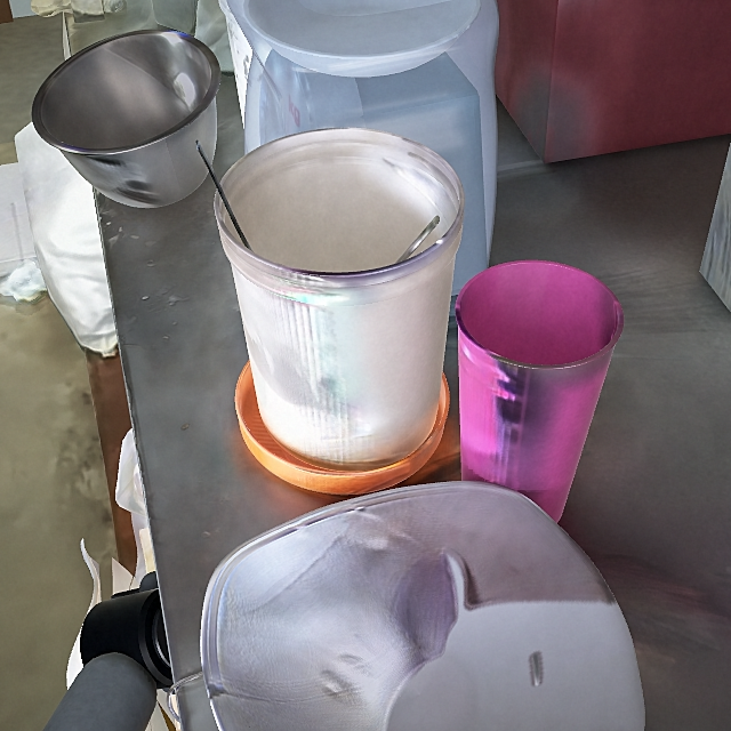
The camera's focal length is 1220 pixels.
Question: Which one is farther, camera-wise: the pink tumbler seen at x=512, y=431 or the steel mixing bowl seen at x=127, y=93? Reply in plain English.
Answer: The farther one is the steel mixing bowl.

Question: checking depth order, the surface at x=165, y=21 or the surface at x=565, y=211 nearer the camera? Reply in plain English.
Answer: The surface at x=565, y=211 is nearer the lens.

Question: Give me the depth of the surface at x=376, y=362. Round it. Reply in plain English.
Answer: It's about 0.66 meters away.

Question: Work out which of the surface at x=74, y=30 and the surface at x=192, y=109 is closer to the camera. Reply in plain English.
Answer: Looks like the surface at x=192, y=109.

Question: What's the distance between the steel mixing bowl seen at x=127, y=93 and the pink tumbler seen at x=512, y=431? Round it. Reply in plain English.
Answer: It comes to 0.53 meters.

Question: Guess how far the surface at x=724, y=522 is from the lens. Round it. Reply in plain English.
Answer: That's 0.70 meters.

